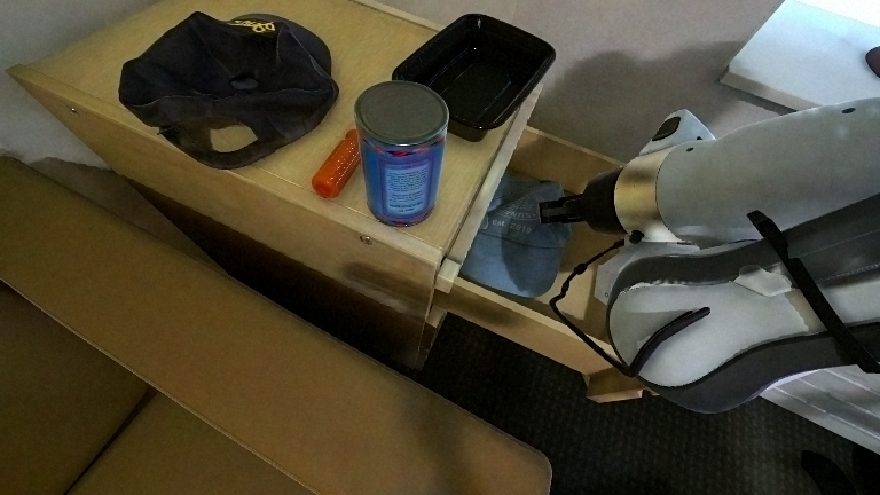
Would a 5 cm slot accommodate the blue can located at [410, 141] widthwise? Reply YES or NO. NO
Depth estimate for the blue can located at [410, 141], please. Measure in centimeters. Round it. 24 cm
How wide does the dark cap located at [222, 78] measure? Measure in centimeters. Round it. 17 cm
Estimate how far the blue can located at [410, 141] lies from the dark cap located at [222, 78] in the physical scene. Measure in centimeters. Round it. 30 cm
